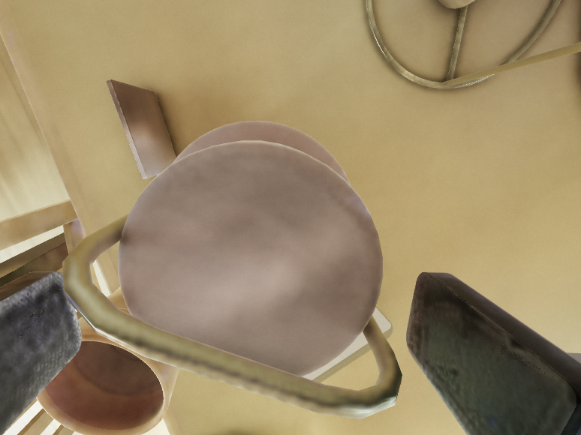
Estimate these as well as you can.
<question>Relative to where the hand is now, is the small packet at pixel (x=156, y=145) left or right?</question>
<answer>left</answer>
<question>Relative to where the hand is now, is pixel (x=106, y=124) left or right?</question>
<answer>left</answer>
<question>Relative to where the hand is now, is pixel (x=122, y=427) left or right?</question>
<answer>left</answer>
<question>Relative to where the hand is now, is pixel (x=361, y=97) left or right?</question>
<answer>right</answer>
<question>In the direction the fingers point, how far is the small packet at pixel (x=156, y=145) ahead of the jaws? Use centimeters.</question>
<answer>19.2cm</answer>
